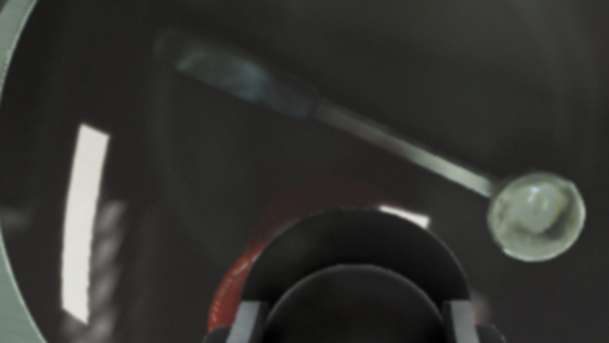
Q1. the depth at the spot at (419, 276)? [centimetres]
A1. 19.9 centimetres, roughly.

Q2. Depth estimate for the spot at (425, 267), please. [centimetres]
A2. 19.9 centimetres or so.

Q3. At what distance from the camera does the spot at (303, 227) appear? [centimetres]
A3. 20.1 centimetres.

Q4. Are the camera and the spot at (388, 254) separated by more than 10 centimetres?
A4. Yes.

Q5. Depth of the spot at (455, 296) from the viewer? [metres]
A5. About 0.202 metres from the camera.

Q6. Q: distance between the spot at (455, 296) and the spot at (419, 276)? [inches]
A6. About 0.5 inches, straight-line.

